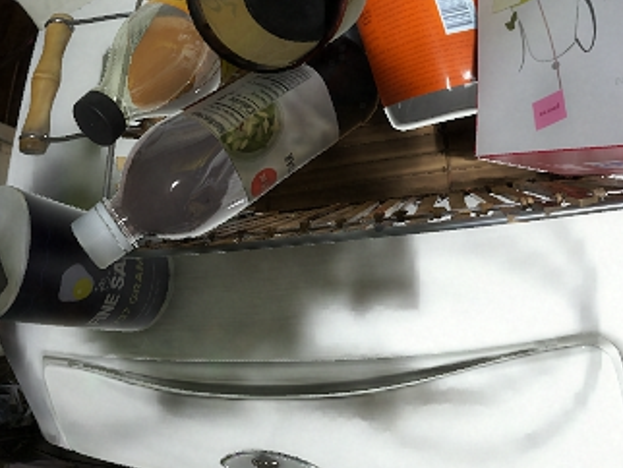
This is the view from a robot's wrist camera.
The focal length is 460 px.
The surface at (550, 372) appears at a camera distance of 25 centimeters.
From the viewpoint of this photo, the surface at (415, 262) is 28 centimeters away.
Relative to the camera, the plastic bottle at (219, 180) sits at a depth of 22 centimeters.
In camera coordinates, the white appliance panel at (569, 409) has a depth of 25 centimeters.
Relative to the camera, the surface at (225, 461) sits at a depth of 35 centimeters.
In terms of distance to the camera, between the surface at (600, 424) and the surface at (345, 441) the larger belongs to the surface at (345, 441).
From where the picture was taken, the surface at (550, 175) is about 24 centimeters away.
